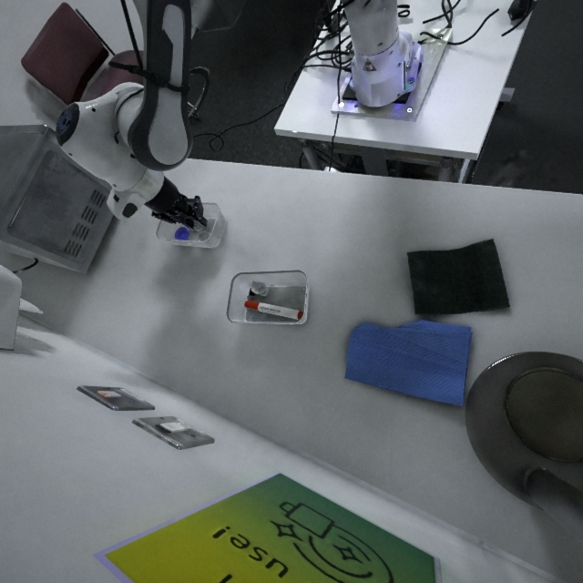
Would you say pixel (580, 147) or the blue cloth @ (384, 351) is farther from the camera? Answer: Pixel (580, 147) is the more distant one.
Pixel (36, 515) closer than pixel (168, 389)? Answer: yep
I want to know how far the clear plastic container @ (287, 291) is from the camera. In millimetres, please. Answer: Roughly 702 millimeters from the viewpoint.
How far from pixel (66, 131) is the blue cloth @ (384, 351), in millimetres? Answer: That's roughly 631 millimeters.
